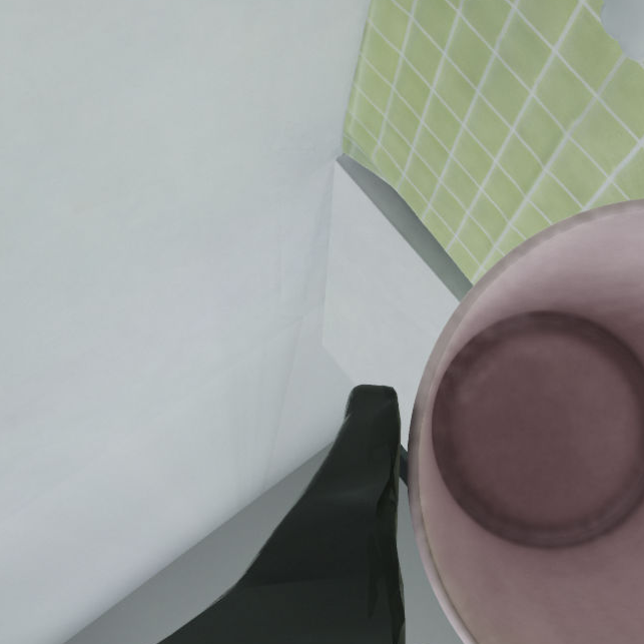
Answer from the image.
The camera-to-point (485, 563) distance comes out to 16.1 centimeters.
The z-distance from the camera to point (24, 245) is 65.4 centimeters.
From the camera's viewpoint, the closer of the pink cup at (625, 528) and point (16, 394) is the pink cup at (625, 528).
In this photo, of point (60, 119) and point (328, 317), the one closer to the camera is point (60, 119).
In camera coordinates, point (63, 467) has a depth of 131.9 centimeters.
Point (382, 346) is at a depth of 117.5 centimeters.
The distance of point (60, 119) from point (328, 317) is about 82.3 centimeters.
